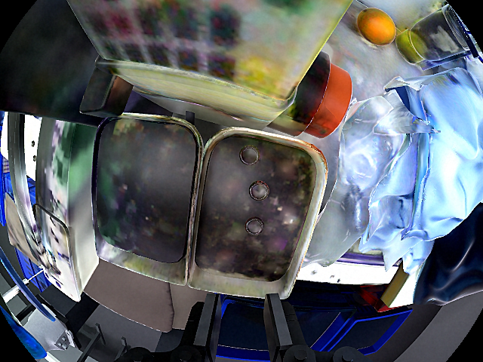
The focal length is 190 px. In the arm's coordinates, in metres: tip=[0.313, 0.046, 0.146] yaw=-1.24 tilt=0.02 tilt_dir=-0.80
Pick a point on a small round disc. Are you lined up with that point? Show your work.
Small round disc: pixel (255, 229)
Going straight down, the gripper lands at: (240, 262)
Gap right in the image ≈ 0.010 m
Gap up in the image ≈ 0.030 m
Image right, in the arm's axes = (cos(yaw), sin(yaw)) = (cos(-1.24), sin(-1.24)) = (0.325, -0.946)
Image up, in the arm's axes = (-sin(yaw), cos(yaw)) = (0.946, 0.325)
Move = gap right × image right + gap up × image up = 0.010 × (0.325, -0.946) + 0.030 × (0.946, 0.325) = (0.032, 0.000) m
Target = tip + move = (0.313, 0.046) + (0.032, 0.000) = (0.345, 0.046) m
Distance to move = √(0.032² + 0.000²) = 0.032 m
Lined up (within 0.02 m)? 0.032 ≥ 0.02, so no
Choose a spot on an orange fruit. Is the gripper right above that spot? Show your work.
Orange fruit: pixel (373, 26)
Going straight down, the gripper lands at: (240, 262)
Gap right in the image ≈ 0.195 m
Gap up in the image ≈ 0.284 m
Image right, in the arm's axes = (cos(yaw), sin(yaw)) = (cos(-1.24), sin(-1.24)) = (0.325, -0.946)
Image up, in the arm's axes = (-sin(yaw), cos(yaw)) = (0.946, 0.325)
Move = gap right × image right + gap up × image up = 0.195 × (0.325, -0.946) + 0.284 × (0.946, 0.325) = (0.332, -0.092) m
Target = tip + move = (0.313, 0.046) + (0.332, -0.092) = (0.645, -0.046) m
Distance to move = √(0.332² + (-0.092)²) = 0.345 m
Lined up (within 0.02 m)? 0.345 ≥ 0.02, so no
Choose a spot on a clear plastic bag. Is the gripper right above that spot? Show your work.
Clear plastic bag: pixel (364, 157)
Going straight down, the gripper lands at: (240, 262)
Gap right in the image ≈ 0.141 m
Gap up in the image ≈ 0.084 m
Image right, in the arm's axes = (cos(yaw), sin(yaw)) = (cos(-1.24), sin(-1.24)) = (0.325, -0.946)
Image up, in the arm's axes = (-sin(yaw), cos(yaw)) = (0.946, 0.325)
Move = gap right × image right + gap up × image up = 0.141 × (0.325, -0.946) + 0.084 × (0.946, 0.325) = (0.125, -0.106) m
Target = tip + move = (0.313, 0.046) + (0.125, -0.106) = (0.438, -0.060) m
Distance to move = √(0.125² + (-0.106)²) = 0.164 m
Lined up (within 0.02 m)? 0.164 ≥ 0.02, so no
